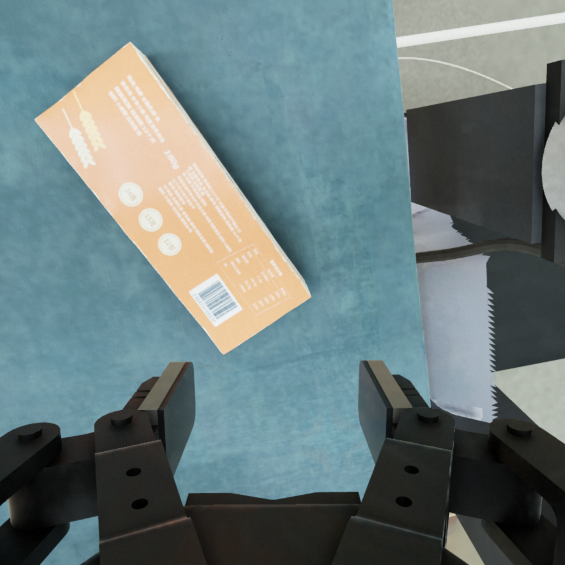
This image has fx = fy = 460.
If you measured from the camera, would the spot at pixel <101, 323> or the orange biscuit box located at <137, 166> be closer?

The orange biscuit box located at <137, 166>.

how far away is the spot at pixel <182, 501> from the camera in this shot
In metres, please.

0.483 metres, roughly.

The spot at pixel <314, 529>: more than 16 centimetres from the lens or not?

No

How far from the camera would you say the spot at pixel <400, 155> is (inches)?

Its depth is about 15.7 inches.

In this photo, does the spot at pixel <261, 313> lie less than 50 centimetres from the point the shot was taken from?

Yes

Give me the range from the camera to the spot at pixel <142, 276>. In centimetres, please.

Depth: 41.1 centimetres.

